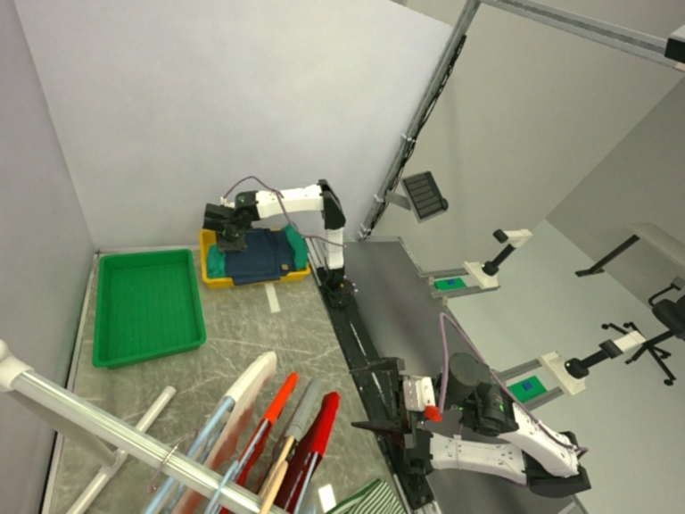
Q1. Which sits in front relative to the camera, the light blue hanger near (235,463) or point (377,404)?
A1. the light blue hanger near (235,463)

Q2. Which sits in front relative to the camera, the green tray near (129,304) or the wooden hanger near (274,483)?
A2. the wooden hanger

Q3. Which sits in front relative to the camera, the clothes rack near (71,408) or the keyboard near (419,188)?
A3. the clothes rack

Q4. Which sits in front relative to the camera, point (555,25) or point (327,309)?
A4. point (555,25)

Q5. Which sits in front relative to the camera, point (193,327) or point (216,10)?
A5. point (216,10)

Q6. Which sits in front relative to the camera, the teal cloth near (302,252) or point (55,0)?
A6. point (55,0)

